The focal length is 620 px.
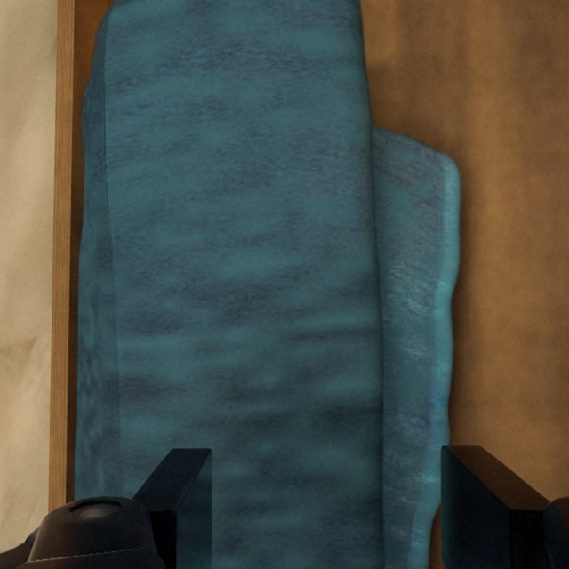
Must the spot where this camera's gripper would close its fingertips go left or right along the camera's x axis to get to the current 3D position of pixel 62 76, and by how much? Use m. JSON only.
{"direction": "left", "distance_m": 0.080}

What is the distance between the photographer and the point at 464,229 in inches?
6.17

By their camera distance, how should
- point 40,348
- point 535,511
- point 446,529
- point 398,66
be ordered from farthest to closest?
point 40,348, point 398,66, point 446,529, point 535,511

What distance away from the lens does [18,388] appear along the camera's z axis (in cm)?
24.8

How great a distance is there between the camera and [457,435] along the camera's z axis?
156 mm

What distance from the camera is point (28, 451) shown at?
244 mm

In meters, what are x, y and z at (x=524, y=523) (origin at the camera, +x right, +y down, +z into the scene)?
(0.030, 0.030, 0.077)

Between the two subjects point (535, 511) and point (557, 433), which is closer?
point (535, 511)

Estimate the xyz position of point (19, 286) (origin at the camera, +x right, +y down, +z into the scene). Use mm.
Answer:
(-107, 1, 249)

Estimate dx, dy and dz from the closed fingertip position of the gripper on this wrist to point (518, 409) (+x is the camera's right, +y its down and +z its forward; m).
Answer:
(0.049, -0.011, 0.034)

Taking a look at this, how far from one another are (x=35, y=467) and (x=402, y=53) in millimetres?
200

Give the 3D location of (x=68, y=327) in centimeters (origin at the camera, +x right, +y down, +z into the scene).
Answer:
(-7.0, 1.4, 20.0)

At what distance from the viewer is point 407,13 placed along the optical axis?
16.5 centimetres

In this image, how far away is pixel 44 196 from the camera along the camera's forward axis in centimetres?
24.3

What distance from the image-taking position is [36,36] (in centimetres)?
24.8

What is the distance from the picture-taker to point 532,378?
0.485ft

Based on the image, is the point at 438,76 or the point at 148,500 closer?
the point at 148,500

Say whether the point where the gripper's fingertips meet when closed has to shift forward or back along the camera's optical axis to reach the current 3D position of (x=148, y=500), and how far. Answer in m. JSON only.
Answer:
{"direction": "back", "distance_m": 0.032}

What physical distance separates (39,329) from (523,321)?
180 mm

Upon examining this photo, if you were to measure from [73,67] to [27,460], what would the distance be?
0.150 m

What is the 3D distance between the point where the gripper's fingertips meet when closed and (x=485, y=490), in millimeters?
37

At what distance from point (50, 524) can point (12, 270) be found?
0.682ft

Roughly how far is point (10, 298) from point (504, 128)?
7.78 inches

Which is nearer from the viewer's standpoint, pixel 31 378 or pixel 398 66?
pixel 398 66

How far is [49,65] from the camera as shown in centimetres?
24.4

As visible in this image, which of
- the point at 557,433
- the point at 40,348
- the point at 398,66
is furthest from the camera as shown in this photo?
the point at 40,348

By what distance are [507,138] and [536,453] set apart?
0.077 meters
